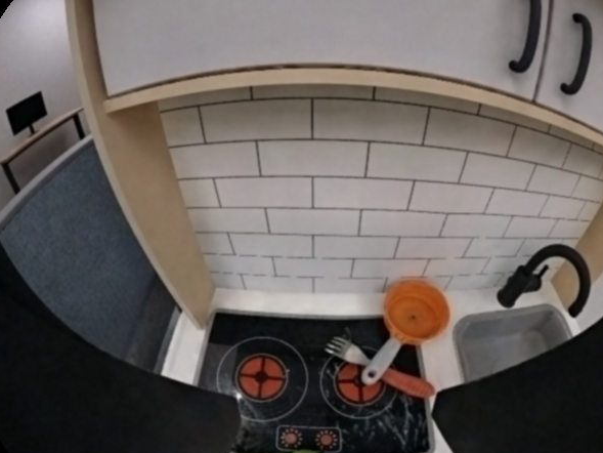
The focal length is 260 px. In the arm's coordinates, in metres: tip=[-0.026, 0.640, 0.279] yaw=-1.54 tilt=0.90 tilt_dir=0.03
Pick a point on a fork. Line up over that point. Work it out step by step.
Fork: at (412, 386)
Going straight down, the gripper lands at: (323, 440)
Error right in the picture ~ 0.096 m
Error up in the picture ~ 0.051 m
Picture right, in the arm's axes = (cos(yaw), sin(yaw)) = (cos(-1.54), sin(-1.54)) = (0.031, -1.000)
Picture up, in the arm's axes = (-sin(yaw), cos(yaw)) = (1.000, 0.031)
Move = error right * picture right + error up * picture up = 0.096 * (0.031, -1.000) + 0.051 * (1.000, 0.031) = (0.054, -0.094) m
Target = tip + move = (-0.026, 0.640) + (0.054, -0.094) = (0.028, 0.546) m
Length of the move = sqrt(0.054**2 + (-0.094)**2) = 0.108 m
Lined up to begin with (within 0.02 m)? 0.108 >= 0.02, so no
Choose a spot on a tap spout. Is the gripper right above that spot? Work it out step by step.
Tap spout: at (582, 264)
Going straight down, the gripper lands at: (323, 440)
Error right in the picture ~ 0.307 m
Error up in the picture ~ 0.106 m
Picture right, in the arm's axes = (cos(yaw), sin(yaw)) = (cos(-1.54), sin(-1.54)) = (0.031, -1.000)
Picture up, in the arm's axes = (-sin(yaw), cos(yaw)) = (1.000, 0.031)
Move = error right * picture right + error up * picture up = 0.307 * (0.031, -1.000) + 0.106 * (1.000, 0.031) = (0.116, -0.304) m
Target = tip + move = (-0.026, 0.640) + (0.116, -0.304) = (0.090, 0.336) m
Length of the move = sqrt(0.116**2 + (-0.304)**2) = 0.325 m
Lined up (within 0.02 m)? 0.325 >= 0.02, so no
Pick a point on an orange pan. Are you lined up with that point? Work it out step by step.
Orange pan: at (401, 298)
Going straight down, the gripper lands at: (323, 440)
Error right in the picture ~ 0.111 m
Error up in the picture ~ 0.180 m
Picture right, in the arm's axes = (cos(yaw), sin(yaw)) = (cos(-1.54), sin(-1.54)) = (0.031, -1.000)
Picture up, in the arm's axes = (-sin(yaw), cos(yaw)) = (1.000, 0.031)
Move = error right * picture right + error up * picture up = 0.111 * (0.031, -1.000) + 0.180 * (1.000, 0.031) = (0.183, -0.105) m
Target = tip + move = (-0.026, 0.640) + (0.183, -0.105) = (0.157, 0.535) m
Length of the move = sqrt(0.183**2 + (-0.105)**2) = 0.211 m
Lined up (within 0.02 m)? 0.211 >= 0.02, so no
